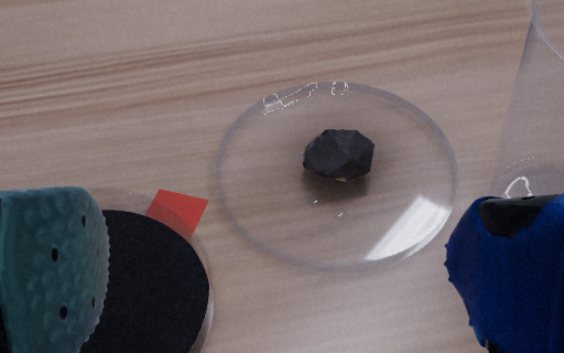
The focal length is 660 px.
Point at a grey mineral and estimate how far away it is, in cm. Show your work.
Pixel: (356, 150)
Endpoints: (305, 148), (372, 159)
Span in the image = sqrt((372 - 305)^2 + (159 - 148)^2) = 68 px
Actual span: about 2.5 cm
Depth = focal length * actual span / span in the image = 660 * 2.5 / 68 = 24.3 cm
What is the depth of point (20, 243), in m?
0.090
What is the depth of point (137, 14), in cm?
32.6
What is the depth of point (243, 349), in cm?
21.1
